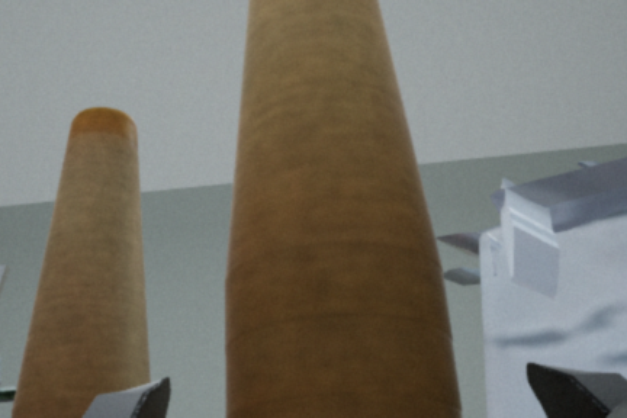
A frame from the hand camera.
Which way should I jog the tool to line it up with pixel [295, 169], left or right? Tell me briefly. Going by the photo, left.
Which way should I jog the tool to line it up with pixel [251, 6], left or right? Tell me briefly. Going by the photo, left.
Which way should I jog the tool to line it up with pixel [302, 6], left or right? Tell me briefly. Going by the photo, left.
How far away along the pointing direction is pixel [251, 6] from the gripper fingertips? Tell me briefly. 76 mm ahead.
